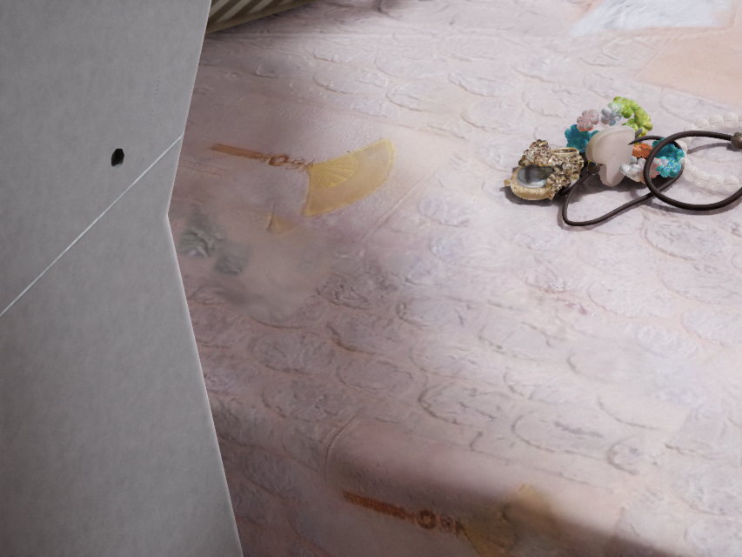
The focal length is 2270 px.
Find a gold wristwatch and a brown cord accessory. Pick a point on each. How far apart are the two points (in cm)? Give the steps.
Gold wristwatch: pixel (544, 171), depth ≈ 117.2 cm
Brown cord accessory: pixel (604, 147), depth ≈ 115.5 cm
Gap across the image ≈ 3.2 cm
Depth gap = 117.2 - 115.5 = 1.7 cm
Total distance = √(gap across the image² + depth gap²) = √(3.2² + 1.7²) = 3.6 cm
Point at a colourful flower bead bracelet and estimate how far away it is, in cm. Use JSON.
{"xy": [616, 108], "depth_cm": 117.7}
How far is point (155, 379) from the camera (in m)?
0.879
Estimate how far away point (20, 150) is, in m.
0.770
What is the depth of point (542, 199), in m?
1.168
